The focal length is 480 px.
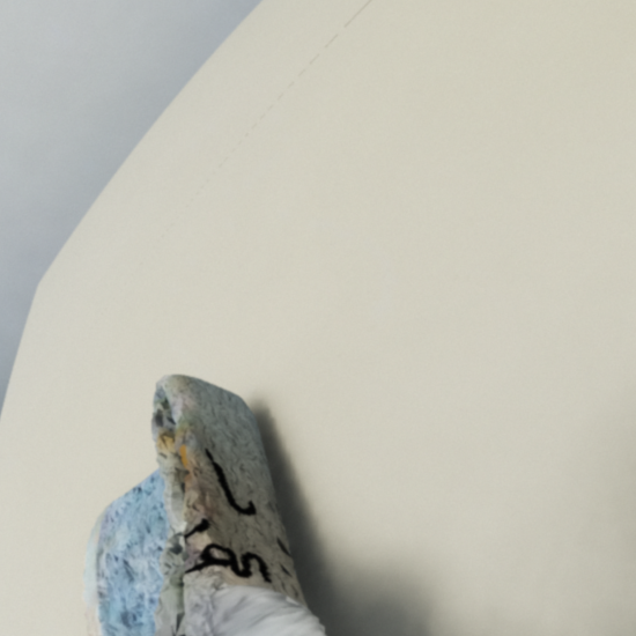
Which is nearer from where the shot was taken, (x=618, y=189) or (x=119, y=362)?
(x=618, y=189)

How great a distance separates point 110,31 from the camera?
1041 millimetres

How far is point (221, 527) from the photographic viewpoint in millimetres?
106

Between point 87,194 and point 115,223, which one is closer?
point 115,223

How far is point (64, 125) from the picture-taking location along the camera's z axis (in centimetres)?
111.2

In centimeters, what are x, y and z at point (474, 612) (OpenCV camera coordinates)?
(4.1, 6.8, 9.7)

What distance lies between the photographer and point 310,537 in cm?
14.1

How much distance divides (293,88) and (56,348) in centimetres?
38.6

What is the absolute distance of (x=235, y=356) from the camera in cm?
22.5

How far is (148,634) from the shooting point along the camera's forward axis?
0.410 ft

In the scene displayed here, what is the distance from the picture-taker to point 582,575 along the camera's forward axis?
0.086 metres

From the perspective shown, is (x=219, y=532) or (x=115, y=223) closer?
(x=219, y=532)

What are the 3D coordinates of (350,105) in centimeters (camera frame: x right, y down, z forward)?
(2.5, -13.2, 28.3)

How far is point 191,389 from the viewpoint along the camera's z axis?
0.509ft

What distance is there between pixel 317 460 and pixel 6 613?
0.962 ft

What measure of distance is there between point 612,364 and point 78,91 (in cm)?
135.5

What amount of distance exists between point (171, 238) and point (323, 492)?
0.297 m

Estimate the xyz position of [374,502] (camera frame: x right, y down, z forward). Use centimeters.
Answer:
(1.8, 5.3, 13.4)

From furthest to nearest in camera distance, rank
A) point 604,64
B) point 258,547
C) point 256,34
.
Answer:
point 256,34 → point 604,64 → point 258,547

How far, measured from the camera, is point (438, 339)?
0.151 m

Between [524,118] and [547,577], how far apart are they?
160mm

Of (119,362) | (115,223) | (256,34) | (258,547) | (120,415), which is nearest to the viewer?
(258,547)

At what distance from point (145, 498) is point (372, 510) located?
0.310ft
